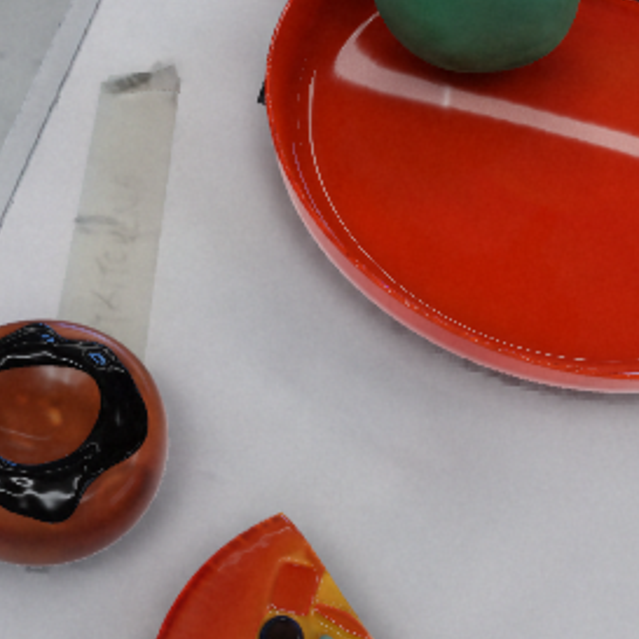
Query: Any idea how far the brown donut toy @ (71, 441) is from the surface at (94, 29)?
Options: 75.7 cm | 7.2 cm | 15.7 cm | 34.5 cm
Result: 15.7 cm
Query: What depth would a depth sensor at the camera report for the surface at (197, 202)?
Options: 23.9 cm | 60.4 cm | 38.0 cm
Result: 38.0 cm
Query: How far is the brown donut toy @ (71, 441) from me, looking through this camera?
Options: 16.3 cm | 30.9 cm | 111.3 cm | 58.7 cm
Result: 30.9 cm
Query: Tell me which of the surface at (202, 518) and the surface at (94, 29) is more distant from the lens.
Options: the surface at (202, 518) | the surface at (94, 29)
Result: the surface at (94, 29)
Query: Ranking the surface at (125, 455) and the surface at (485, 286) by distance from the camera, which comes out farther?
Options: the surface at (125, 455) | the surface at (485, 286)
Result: the surface at (485, 286)
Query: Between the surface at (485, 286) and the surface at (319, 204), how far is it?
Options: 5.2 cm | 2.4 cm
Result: 5.2 cm
